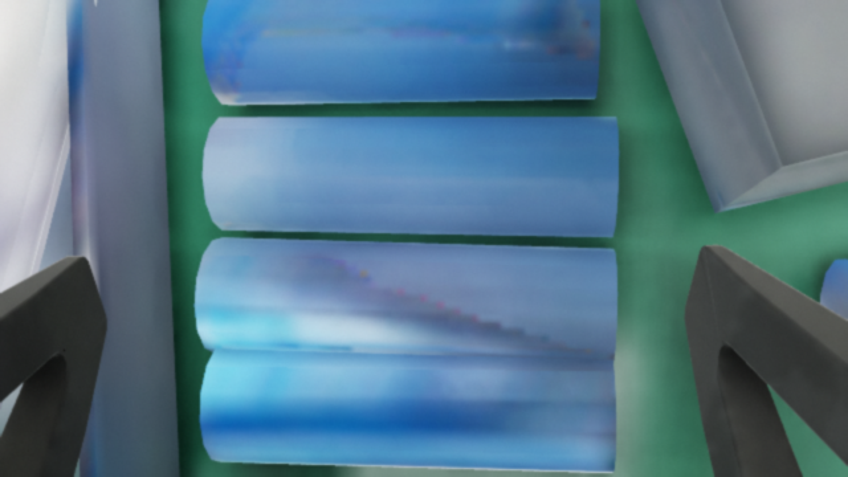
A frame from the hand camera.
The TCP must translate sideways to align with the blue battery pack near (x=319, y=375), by 0.6 inches to the left.
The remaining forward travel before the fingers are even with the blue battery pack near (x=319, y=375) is 0.8 inches.
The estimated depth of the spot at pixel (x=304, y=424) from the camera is 6.4 inches.
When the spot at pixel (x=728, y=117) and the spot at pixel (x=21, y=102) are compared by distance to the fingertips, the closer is the spot at pixel (x=728, y=117).
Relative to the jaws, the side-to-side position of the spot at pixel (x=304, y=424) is 0.7 inches to the left.
